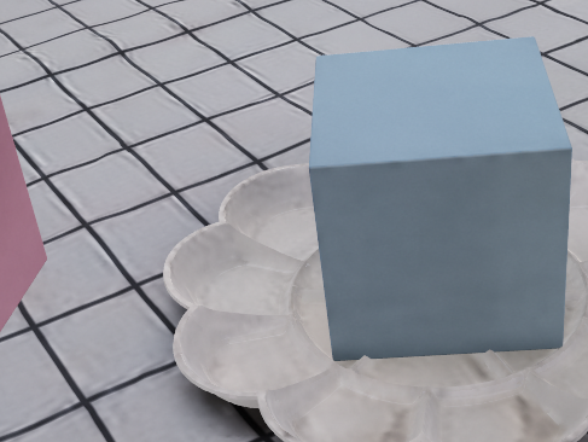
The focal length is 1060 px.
[INFO] the surface at (223, 176) to the light blue cube @ (405, 151) straight line: 15.7 centimeters.
[INFO] the surface at (452, 35) distance from lens: 52.6 centimeters.
[INFO] the light blue cube @ (405, 151) depth value: 28.7 centimeters.
